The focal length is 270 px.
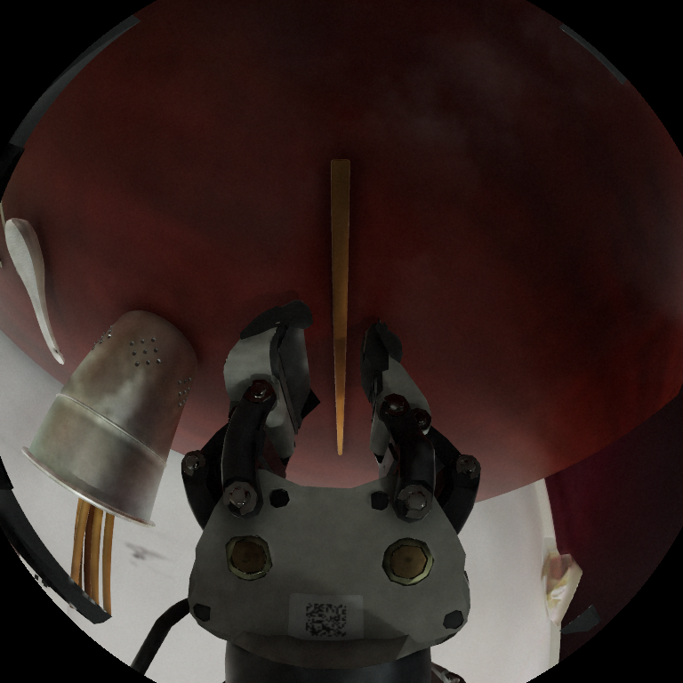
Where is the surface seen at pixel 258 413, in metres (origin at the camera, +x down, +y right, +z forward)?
(0.021, -0.024, 0.072)

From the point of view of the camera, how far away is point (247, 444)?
0.212 ft

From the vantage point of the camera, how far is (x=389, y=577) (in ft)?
0.147

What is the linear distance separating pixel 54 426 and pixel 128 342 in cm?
6.1

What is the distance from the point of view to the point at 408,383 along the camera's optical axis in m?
0.100

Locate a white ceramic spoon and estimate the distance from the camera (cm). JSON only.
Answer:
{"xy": [49, 336], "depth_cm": 13.2}

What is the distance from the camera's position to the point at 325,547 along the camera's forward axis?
0.167 feet

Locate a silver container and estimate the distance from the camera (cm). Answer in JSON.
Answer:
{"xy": [126, 416], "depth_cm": 9.3}

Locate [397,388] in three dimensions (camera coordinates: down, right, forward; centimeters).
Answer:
(1.8, 2.1, 9.8)

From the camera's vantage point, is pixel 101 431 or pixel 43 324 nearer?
pixel 101 431

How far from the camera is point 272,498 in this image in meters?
0.060

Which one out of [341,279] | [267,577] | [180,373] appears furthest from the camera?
[180,373]

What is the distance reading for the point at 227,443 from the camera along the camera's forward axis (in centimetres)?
6.4

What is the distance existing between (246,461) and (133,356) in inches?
3.92

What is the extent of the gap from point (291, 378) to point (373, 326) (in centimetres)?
4.5

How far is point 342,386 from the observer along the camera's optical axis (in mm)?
162

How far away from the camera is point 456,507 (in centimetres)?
6.2

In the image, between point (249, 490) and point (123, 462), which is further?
point (123, 462)

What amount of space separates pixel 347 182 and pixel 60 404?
0.159 m
